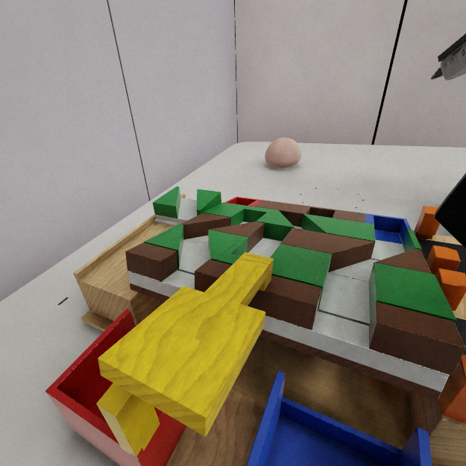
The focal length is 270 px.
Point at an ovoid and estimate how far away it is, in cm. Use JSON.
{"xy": [283, 154], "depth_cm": 50.9}
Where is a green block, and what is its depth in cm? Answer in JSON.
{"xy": [417, 284], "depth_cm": 14.5}
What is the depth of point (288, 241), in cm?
20.0
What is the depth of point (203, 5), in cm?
52.5
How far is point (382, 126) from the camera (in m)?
0.610
